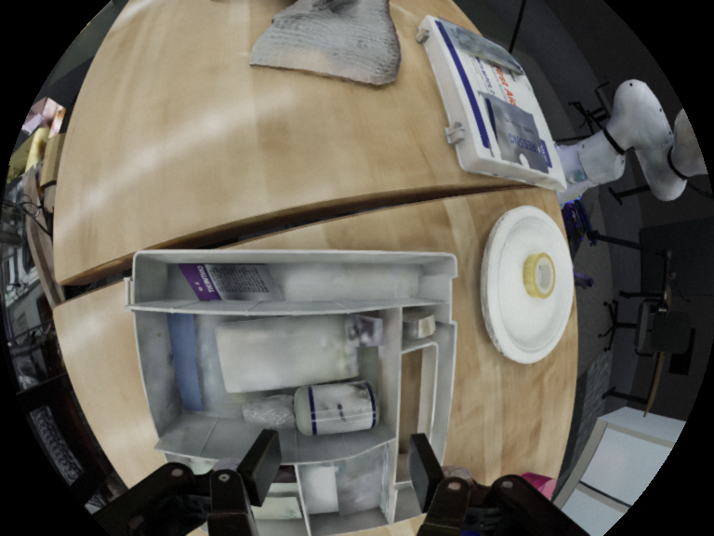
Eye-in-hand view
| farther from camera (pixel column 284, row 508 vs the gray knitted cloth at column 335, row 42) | gray knitted cloth at column 335, row 42 |
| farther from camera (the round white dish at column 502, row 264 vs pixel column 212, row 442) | round white dish at column 502, row 264 |
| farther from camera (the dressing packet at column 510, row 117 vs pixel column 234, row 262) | dressing packet at column 510, row 117 |
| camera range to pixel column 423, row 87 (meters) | 0.206 |
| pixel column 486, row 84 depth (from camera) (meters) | 0.196 |
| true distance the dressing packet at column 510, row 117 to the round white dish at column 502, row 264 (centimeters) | 15.8 |
